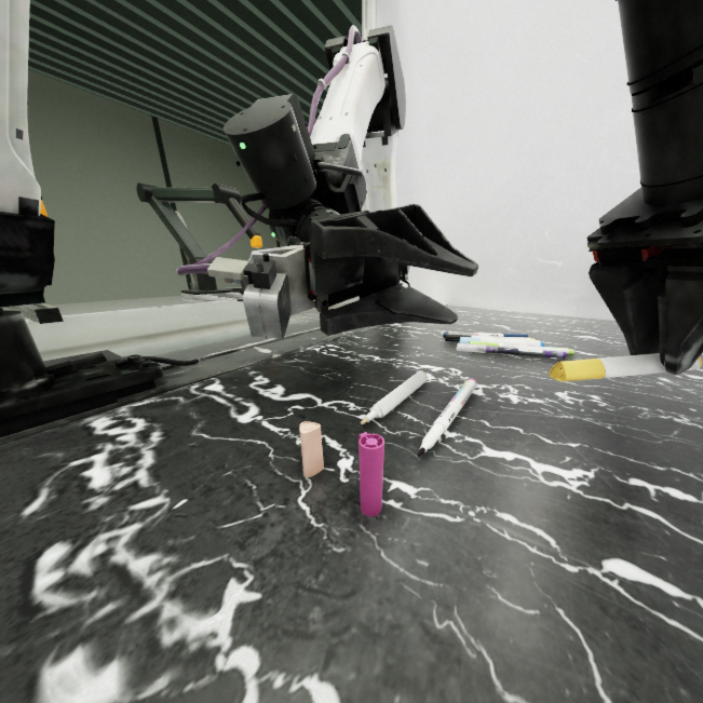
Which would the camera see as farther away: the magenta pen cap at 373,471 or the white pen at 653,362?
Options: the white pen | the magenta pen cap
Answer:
the white pen
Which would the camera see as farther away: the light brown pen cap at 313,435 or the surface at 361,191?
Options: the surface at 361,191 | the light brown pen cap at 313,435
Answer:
the surface at 361,191
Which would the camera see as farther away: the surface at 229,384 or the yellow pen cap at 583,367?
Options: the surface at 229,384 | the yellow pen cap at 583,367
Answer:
the surface at 229,384
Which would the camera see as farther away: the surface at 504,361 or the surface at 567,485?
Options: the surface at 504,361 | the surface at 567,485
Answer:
the surface at 504,361
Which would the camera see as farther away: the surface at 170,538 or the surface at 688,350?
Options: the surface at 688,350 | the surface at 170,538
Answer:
the surface at 688,350
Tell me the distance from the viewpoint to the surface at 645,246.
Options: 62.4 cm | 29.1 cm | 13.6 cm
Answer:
13.6 cm
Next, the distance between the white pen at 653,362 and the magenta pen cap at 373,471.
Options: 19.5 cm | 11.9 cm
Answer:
19.5 cm
